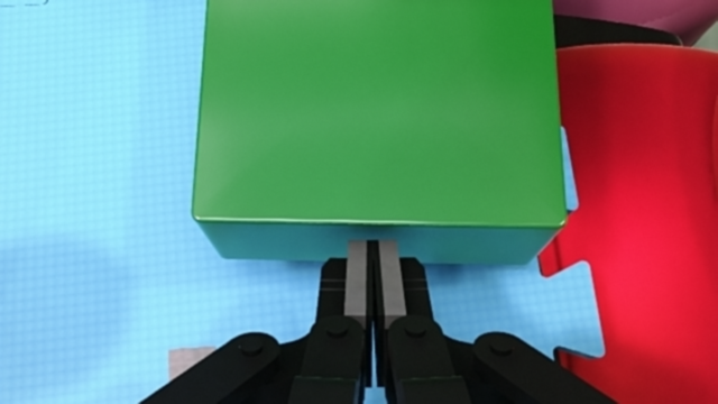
[request] The spot at pixel column 263, row 115: more than 100 millimeters from the lens or not? (Y/N)
[reply] Y
[request] The spot at pixel column 66, row 361: more than 100 millimeters from the lens or not? (Y/N)
[reply] Y
[request] The spot at pixel column 252, row 135: more than 370 millimeters from the lens or not? (Y/N)
[reply] N
[request] The spot at pixel column 190, row 266: more than 100 millimeters from the lens or not? (Y/N)
[reply] Y
[request] The spot at pixel column 204, row 176: more than 500 millimeters from the lens or not? (Y/N)
[reply] N
